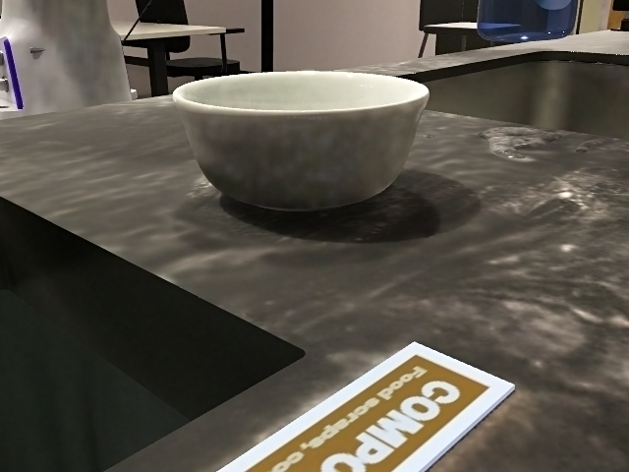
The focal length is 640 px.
Prompt: Report the point-to-point distance between the white bowl @ x=327, y=154 and the surface at x=258, y=442. Round it.
Response: 14 centimetres.

Prompt: how far away is the white bowl @ x=327, y=154 from the camera in this shot
Round it.
Response: 26 centimetres.

Prompt: I want to know how far the surface at x=495, y=302 is from the camera. Round it.
Response: 21 centimetres.

Prompt: Estimate depth: the surface at x=545, y=242. Round it.
Response: 26 centimetres.

Prompt: Distance from the surface at x=545, y=242 to the surface at x=272, y=83? Round it.
Response: 17 centimetres.

Prompt: How far into the scene is the surface at x=556, y=346, counting from the camera? Round it.
Response: 19 centimetres.

